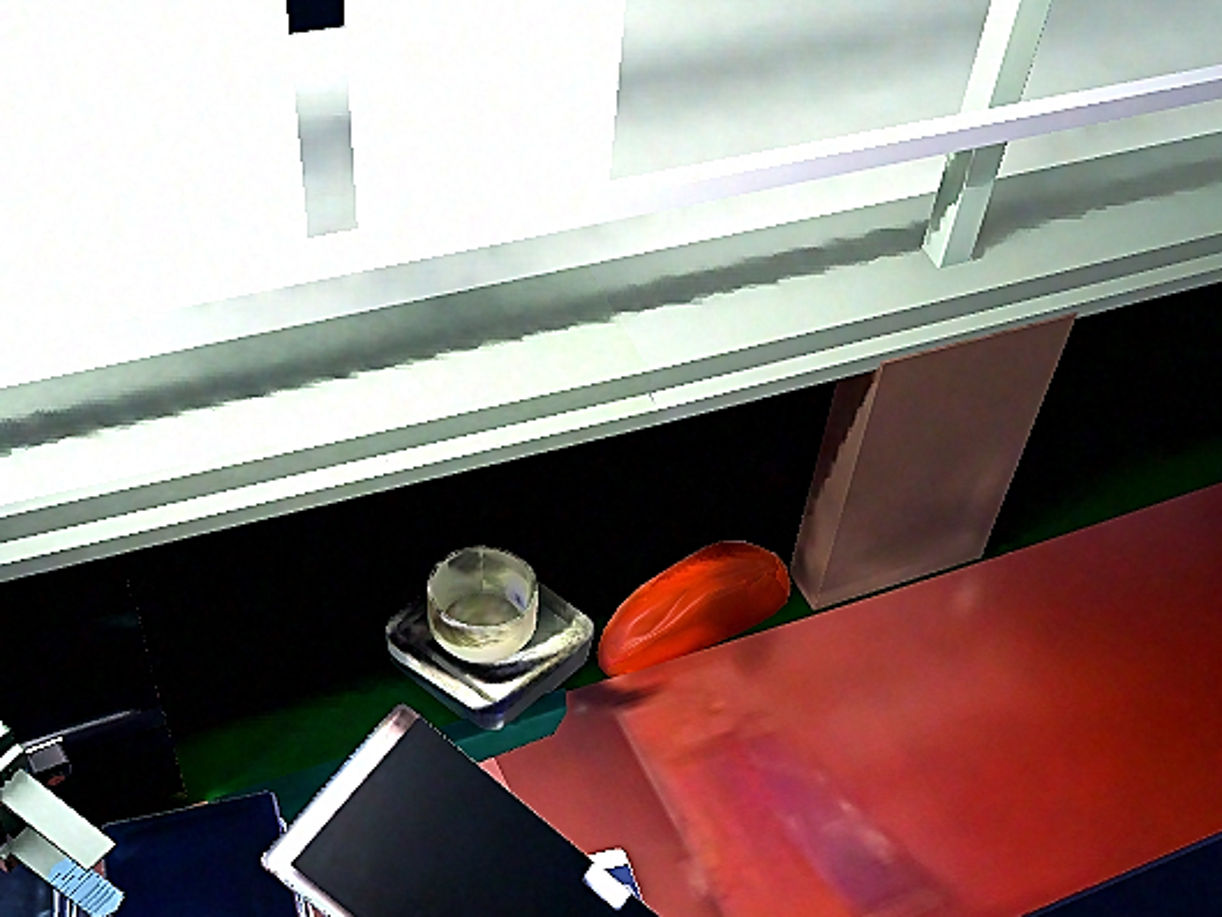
Do you think the whitish pot or the long rail at 389,421 is closer to the camera?

the long rail

How broad is the whitish pot, in m?

0.18 meters

